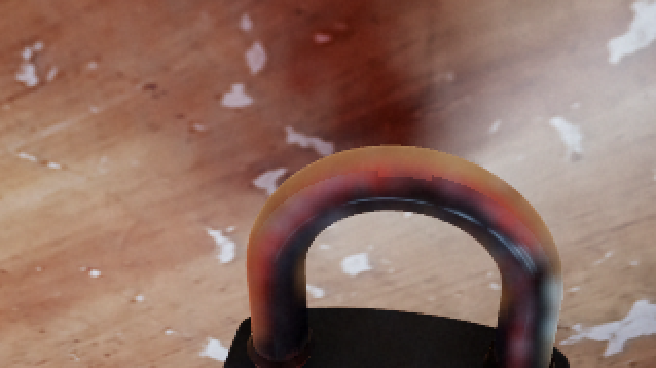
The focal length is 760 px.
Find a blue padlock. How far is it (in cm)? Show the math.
Pixel: (323, 366)
Endpoints: (250, 316), (558, 316)
Size in the image = 558 - 250 = 308 px
Physical size ≈ 3.1 cm
Distance = focal length · physical size / size in the image = 760 · 3.1 / 308 = 7.6 cm
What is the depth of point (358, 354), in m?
0.083
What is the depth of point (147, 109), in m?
0.122
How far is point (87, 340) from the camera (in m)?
0.151
